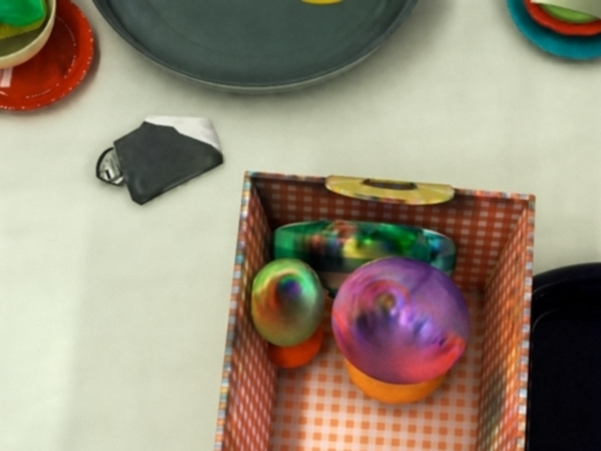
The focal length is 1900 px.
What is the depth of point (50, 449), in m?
1.206
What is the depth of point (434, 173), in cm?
128.5
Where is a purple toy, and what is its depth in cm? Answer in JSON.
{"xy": [407, 324], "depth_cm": 111.1}
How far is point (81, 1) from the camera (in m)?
1.318
